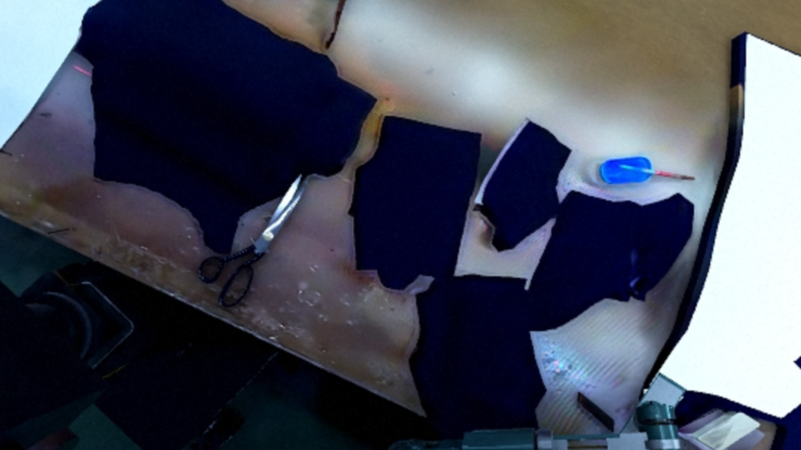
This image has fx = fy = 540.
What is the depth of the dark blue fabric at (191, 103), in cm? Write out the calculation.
Actual span ≈ 49.5 cm
Opposite edges: (81, 35), (307, 176)
Span in the image = √((307 - 81)² + (176 - 35)²) = 266 px
Distance from the camera = focal length × actual span / span in the image = 540 × 49.5 / 266 = 100.5 cm
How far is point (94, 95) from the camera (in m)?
1.00
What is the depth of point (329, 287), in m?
1.03
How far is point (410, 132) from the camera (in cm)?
107.5
